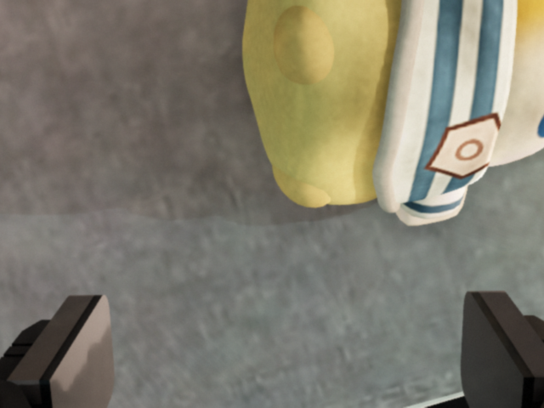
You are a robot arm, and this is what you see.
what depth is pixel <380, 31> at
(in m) 0.270 meters.
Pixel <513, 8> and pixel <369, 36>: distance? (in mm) 58 millimeters.
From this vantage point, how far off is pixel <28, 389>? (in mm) 115 millimeters.
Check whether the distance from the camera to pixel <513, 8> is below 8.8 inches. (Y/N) N.
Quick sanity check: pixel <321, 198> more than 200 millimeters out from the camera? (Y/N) Y.
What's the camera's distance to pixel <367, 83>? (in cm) 27.2 centimeters.
